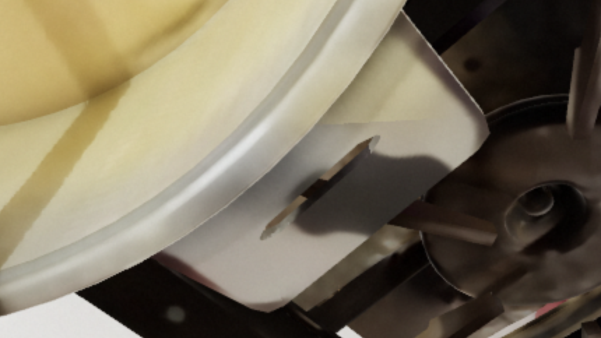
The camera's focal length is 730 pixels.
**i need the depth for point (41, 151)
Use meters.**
around 0.226 metres

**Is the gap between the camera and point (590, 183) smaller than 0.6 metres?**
yes

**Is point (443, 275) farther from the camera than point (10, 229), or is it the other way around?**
point (443, 275)

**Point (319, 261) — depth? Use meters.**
around 0.189 metres

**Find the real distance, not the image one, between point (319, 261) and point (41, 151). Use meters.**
around 0.099 metres

